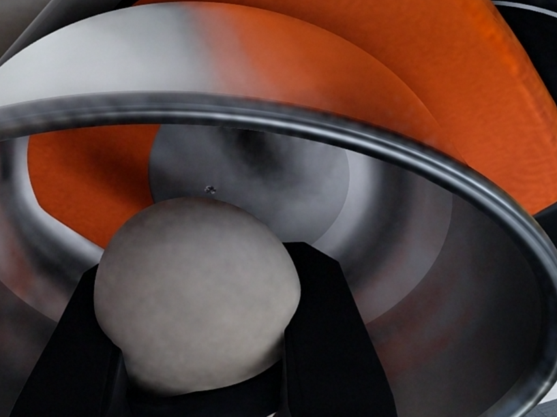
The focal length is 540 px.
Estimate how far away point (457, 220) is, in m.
0.108
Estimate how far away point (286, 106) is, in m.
0.053
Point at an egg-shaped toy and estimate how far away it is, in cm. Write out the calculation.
Pixel: (208, 274)
Edge pixels: (94, 306), (297, 306)
Size in pixels = 297 - 94 = 203 px
Actual size ≈ 3.4 cm
Distance = focal length × actual size / size in pixels = 540 × 3.4 / 203 = 9.0 cm
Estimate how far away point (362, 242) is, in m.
0.138
